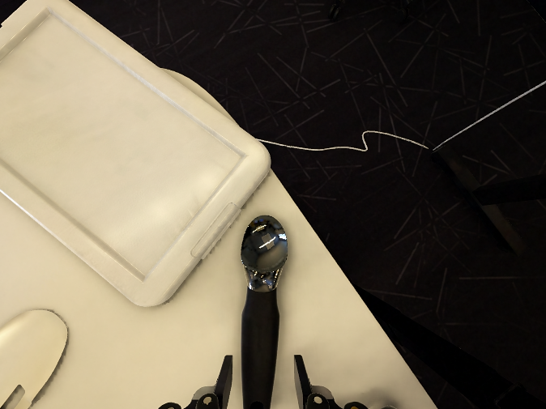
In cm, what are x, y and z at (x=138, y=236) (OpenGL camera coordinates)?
(-13.5, -3.2, -17.9)

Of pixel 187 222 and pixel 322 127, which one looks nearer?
pixel 187 222

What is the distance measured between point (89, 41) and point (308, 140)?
3.008ft

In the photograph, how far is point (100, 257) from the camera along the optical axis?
0.17 metres

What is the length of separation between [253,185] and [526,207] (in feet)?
5.23

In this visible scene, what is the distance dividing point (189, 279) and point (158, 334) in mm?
59

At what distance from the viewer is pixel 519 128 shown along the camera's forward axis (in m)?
1.10

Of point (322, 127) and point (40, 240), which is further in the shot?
point (322, 127)

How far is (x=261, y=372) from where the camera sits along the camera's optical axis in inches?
6.12

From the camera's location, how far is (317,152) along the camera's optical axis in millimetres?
1012

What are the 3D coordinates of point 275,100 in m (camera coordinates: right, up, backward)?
(0.005, 0.567, -1.039)

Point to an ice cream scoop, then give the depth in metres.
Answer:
[262, 326], 0.159 metres

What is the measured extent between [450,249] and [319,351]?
117.2 cm

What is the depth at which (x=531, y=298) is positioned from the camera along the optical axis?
0.97 m

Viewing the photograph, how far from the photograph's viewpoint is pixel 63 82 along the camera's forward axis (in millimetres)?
197

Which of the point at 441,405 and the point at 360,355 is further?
the point at 441,405

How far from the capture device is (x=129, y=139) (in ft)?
0.63

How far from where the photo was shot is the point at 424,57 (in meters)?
1.13
